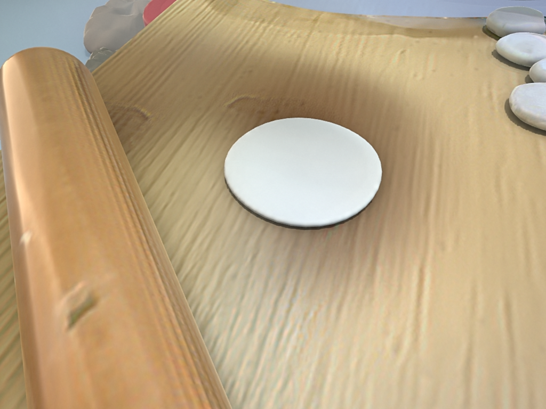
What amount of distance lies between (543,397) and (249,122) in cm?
12.1

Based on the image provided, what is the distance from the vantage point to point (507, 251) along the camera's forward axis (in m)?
0.120

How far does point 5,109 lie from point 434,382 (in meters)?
0.130

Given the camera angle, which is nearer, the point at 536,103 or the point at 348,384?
the point at 348,384

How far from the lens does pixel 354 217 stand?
0.428ft

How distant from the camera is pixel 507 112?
168 millimetres

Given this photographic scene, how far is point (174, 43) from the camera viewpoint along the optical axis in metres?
0.214

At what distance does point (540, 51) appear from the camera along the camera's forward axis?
0.617ft

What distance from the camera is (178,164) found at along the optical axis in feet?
0.488

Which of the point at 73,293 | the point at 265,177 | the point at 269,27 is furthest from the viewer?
the point at 269,27

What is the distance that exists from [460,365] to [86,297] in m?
0.078

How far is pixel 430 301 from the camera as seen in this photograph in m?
0.110

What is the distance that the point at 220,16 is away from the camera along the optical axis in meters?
0.237

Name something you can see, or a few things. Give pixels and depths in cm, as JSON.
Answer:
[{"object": "small white dough disc", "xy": [315, 163], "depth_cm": 14.4}]

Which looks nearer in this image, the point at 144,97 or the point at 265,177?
the point at 265,177

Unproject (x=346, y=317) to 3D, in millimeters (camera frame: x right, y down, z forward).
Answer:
(18, 27, 107)

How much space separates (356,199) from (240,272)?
1.63 inches

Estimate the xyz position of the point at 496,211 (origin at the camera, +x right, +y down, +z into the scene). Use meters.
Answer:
(0.066, 0.002, 0.131)
